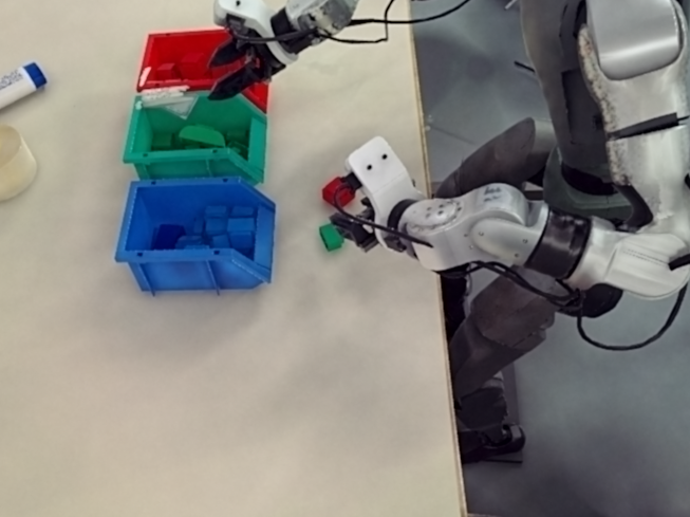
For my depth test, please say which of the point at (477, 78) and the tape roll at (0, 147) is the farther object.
the point at (477, 78)

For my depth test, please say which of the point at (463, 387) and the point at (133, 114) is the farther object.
the point at (463, 387)

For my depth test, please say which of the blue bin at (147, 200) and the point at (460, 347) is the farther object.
the point at (460, 347)

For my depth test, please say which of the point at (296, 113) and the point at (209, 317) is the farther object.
the point at (296, 113)

